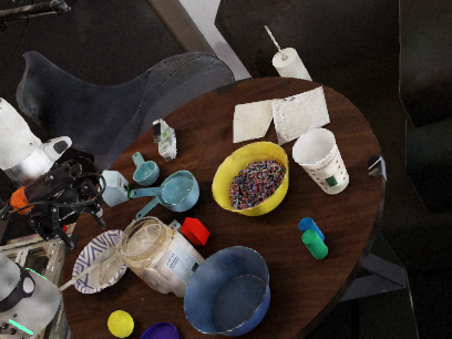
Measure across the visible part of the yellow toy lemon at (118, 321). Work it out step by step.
Real size: about 5.5 cm
Opposite edges: (111, 314), (130, 333)
Size in the image = sqrt((130 - 111)^2 + (333 - 314)^2) = 27 px
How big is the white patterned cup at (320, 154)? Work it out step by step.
Real size: about 13.5 cm
Opposite edges: (302, 135), (347, 182)
Size in the image = sqrt((347 - 302)^2 + (182 - 135)^2) = 65 px
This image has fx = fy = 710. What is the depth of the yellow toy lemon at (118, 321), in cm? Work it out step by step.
Distance = focal length * real size / size in the image = 710 * 5.5 / 27 = 144.6 cm
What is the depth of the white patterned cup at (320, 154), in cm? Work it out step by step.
Distance = focal length * real size / size in the image = 710 * 13.5 / 65 = 147.5 cm
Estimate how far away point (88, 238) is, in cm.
163.7
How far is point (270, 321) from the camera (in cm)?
128.2
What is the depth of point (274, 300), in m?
1.31
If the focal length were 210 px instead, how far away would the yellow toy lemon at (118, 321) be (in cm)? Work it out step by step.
Distance = focal length * real size / size in the image = 210 * 5.5 / 27 = 42.8 cm
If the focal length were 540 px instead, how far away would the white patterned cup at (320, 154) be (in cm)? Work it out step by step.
Distance = focal length * real size / size in the image = 540 * 13.5 / 65 = 112.2 cm
